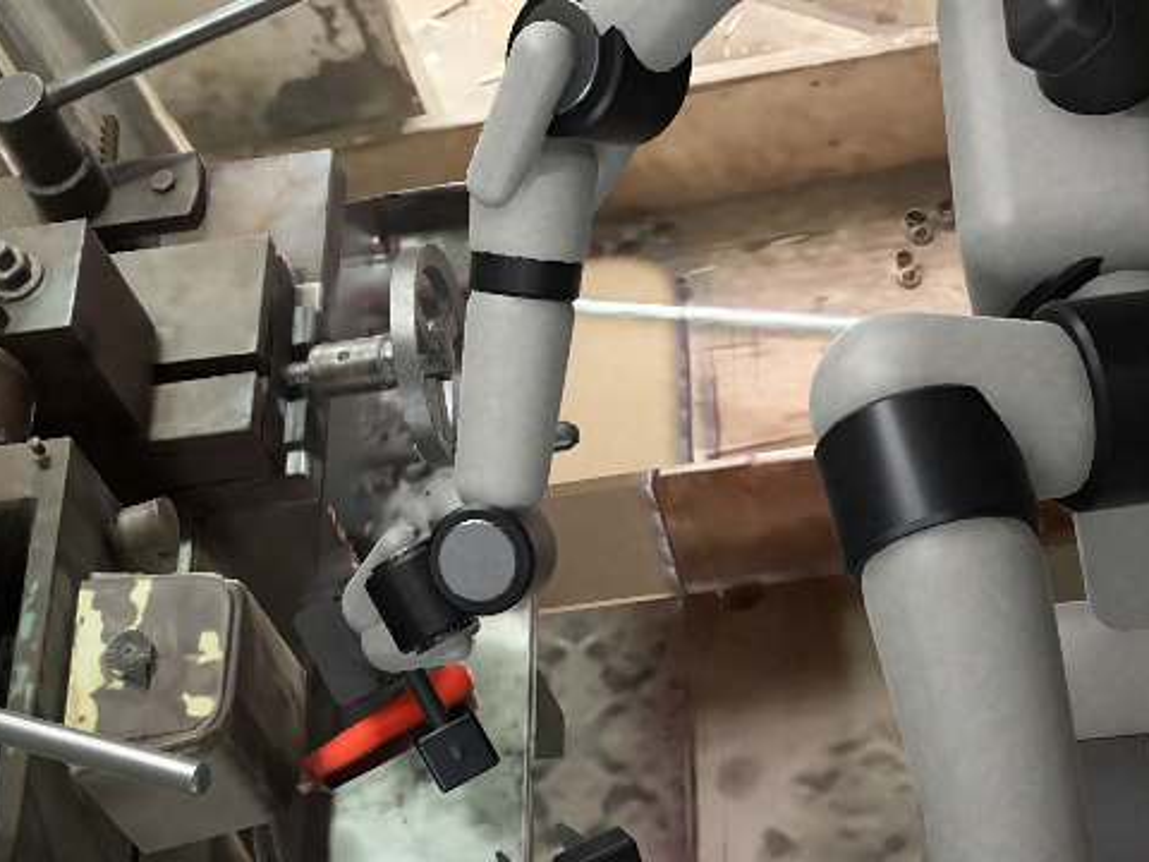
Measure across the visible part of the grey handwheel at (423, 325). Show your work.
Physical size ≈ 12.8 cm
Opposite edges: (415, 445), (430, 242)
Size in the image = √((430 − 415)² + (445 − 242)²) = 204 px
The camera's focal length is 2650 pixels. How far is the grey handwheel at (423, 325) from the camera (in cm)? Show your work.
Depth = focal length × physical size ÷ size in the image = 2650 × 12.8 ÷ 204 = 166.3 cm
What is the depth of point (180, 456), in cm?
157.1
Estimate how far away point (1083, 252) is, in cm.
120.1
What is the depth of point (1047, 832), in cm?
108.4
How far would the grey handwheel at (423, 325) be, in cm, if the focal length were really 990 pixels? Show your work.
Depth = focal length × physical size ÷ size in the image = 990 × 12.8 ÷ 204 = 62.1 cm
